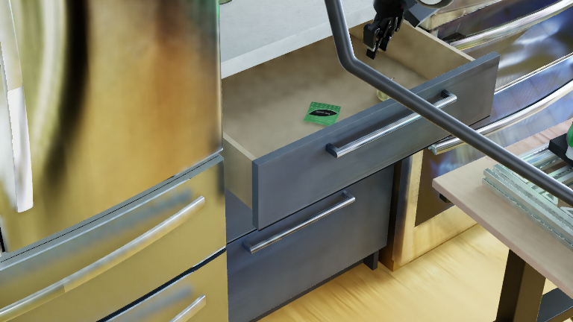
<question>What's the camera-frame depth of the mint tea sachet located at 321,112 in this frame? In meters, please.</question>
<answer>Roughly 2.27 m.</answer>
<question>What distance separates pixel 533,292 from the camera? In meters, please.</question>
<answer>Roughly 2.43 m.</answer>
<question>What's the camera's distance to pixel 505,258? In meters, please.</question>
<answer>Roughly 2.97 m.</answer>
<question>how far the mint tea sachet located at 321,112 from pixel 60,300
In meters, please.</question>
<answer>Roughly 0.76 m.</answer>
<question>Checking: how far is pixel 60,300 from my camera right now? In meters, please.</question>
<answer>Roughly 1.79 m.</answer>
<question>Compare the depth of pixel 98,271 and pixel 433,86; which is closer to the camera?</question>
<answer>Pixel 98,271.</answer>
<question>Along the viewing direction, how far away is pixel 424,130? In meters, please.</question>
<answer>Roughly 2.18 m.</answer>
